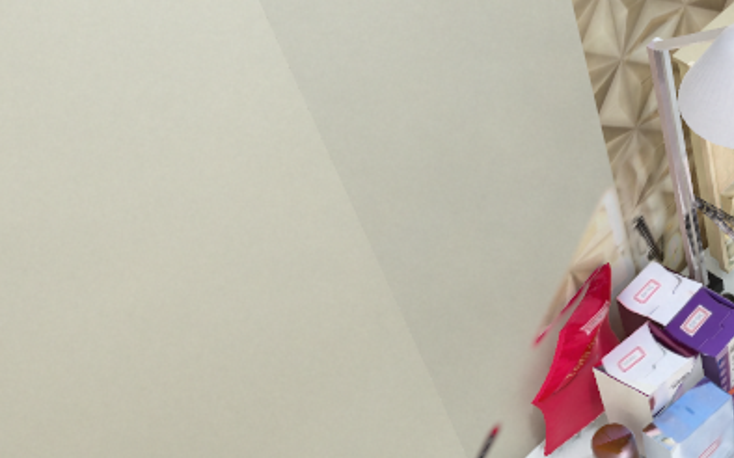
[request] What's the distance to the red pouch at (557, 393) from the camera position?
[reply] 1.53 m.
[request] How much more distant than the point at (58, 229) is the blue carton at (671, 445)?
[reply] 0.41 m.
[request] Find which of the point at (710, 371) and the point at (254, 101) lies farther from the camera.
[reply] The point at (710, 371).
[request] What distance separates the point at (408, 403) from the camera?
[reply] 1.43 m.
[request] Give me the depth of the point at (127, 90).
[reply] 1.01 m.
